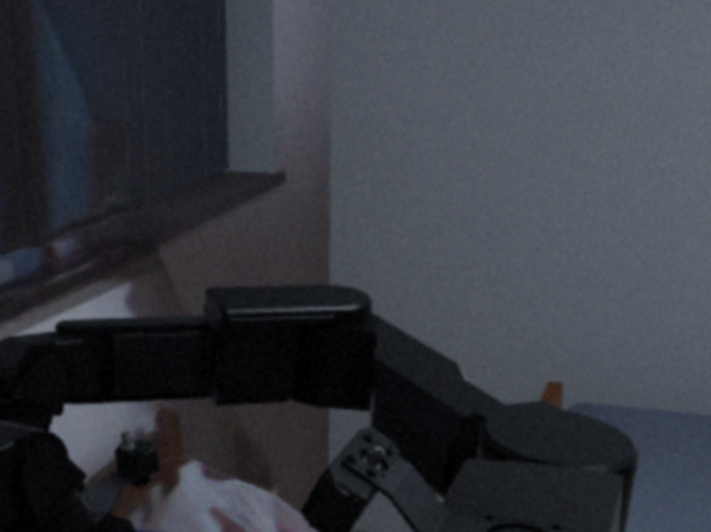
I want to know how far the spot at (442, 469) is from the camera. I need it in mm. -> 986 mm
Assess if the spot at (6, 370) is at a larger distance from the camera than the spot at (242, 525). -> no
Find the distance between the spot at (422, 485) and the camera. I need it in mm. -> 772 mm
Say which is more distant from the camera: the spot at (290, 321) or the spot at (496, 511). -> the spot at (290, 321)
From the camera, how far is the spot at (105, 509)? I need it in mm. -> 907 mm
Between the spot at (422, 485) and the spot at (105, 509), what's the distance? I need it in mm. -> 276 mm
